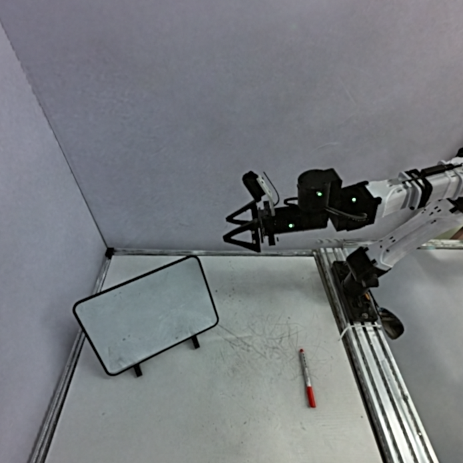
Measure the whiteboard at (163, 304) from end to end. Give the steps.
Real span: about 30.2 cm
Edge pixels: (88, 342), (207, 283)
Span in pixels = sqrt((207 - 88)^2 + (342 - 283)^2) = 133 px
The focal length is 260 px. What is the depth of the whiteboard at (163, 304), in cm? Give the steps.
Distance = focal length * real span / span in pixels = 260 * 30.2 / 133 = 59.0 cm
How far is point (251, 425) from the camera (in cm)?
57.3
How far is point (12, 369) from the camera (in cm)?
50.5
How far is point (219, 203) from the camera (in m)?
0.784
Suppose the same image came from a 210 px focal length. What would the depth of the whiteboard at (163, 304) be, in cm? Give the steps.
Distance = focal length * real span / span in pixels = 210 * 30.2 / 133 = 47.7 cm
